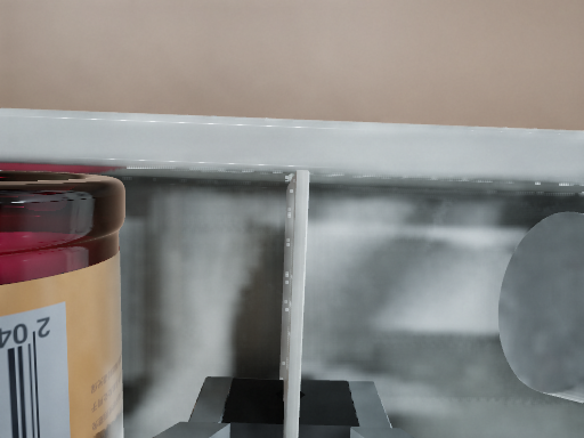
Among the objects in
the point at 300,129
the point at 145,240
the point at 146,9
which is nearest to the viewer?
the point at 300,129

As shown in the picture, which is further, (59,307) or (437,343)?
(437,343)

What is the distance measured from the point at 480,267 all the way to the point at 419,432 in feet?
0.124

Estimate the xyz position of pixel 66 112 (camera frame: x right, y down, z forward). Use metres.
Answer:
(-0.028, -0.013, 0.056)

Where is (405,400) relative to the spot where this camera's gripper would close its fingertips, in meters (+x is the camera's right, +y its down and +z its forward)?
(0.025, 0.001, 0.007)

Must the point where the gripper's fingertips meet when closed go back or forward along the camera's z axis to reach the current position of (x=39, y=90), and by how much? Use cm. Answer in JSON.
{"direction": "forward", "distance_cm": 10.0}

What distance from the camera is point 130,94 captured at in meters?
0.188

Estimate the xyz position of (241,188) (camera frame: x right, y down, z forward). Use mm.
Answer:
(-10, -6, 89)

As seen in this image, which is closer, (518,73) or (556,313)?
(556,313)

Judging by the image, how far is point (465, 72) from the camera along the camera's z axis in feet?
0.613

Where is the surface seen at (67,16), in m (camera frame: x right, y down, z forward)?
(-0.091, -0.083, 0.184)

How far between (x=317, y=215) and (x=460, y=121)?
0.413ft

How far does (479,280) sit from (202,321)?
0.057 m

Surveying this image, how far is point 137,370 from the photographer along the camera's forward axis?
94 mm

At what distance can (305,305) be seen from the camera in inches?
3.63

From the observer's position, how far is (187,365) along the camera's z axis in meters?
0.094

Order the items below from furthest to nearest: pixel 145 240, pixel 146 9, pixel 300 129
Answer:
pixel 146 9, pixel 145 240, pixel 300 129

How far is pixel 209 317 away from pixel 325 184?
0.118 feet

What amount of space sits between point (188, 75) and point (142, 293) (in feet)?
0.399

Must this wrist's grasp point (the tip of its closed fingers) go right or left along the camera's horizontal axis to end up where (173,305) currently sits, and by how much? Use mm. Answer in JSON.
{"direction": "left", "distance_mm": 23}

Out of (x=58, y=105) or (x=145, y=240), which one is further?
(x=58, y=105)

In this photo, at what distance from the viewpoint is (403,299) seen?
0.302ft

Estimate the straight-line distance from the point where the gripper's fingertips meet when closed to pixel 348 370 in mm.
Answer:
15

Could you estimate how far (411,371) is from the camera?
0.309ft

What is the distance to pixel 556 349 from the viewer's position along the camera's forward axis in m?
0.064

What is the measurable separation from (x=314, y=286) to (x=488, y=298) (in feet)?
0.117

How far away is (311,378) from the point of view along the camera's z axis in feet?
0.309
